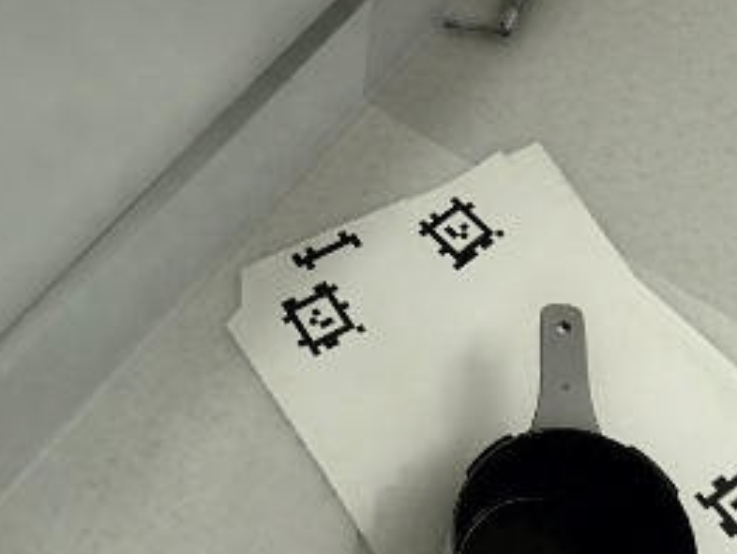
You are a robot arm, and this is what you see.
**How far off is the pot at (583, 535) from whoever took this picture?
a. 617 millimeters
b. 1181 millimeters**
a.

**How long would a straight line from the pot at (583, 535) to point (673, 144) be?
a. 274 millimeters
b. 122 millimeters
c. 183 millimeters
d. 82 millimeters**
a.

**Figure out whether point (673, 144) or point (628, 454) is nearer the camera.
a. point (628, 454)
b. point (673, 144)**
a.

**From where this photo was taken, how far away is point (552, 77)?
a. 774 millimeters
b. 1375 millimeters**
a.

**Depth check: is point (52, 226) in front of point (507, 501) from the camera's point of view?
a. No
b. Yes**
b.

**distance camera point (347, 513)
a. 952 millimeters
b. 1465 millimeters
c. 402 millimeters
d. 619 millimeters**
d.

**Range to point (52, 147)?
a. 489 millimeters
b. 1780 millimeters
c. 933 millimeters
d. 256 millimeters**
a.

